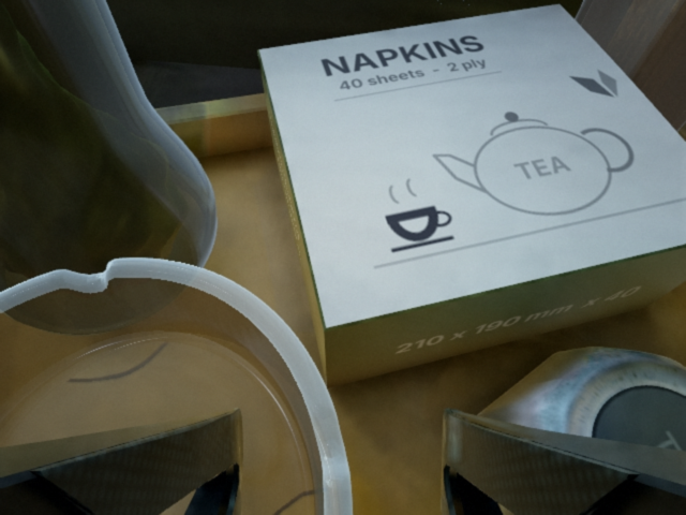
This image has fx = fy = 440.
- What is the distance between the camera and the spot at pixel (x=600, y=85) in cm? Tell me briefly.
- Around 13.3 cm.
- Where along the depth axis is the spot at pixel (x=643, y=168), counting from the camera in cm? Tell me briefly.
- That's 11.6 cm.
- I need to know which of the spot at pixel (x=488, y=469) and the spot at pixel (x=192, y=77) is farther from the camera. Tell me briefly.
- The farther one is the spot at pixel (x=192, y=77).
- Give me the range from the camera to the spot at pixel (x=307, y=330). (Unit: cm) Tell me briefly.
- It's 14.2 cm away.
